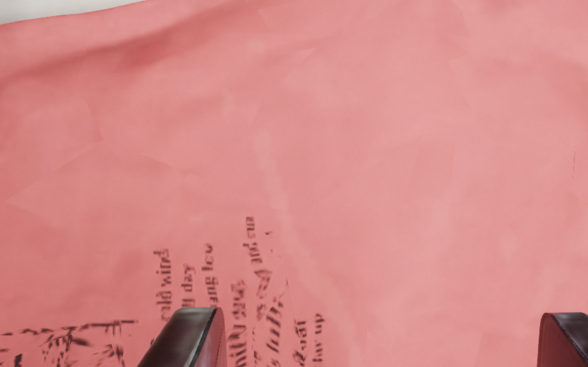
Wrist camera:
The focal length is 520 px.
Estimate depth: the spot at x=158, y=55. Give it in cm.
19.7 centimetres

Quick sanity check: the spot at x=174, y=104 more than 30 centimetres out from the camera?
no

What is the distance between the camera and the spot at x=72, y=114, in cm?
20.1 centimetres

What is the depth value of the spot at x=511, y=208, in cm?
21.2 centimetres

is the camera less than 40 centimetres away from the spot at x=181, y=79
yes

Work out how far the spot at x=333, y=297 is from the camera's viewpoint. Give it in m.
0.220 metres

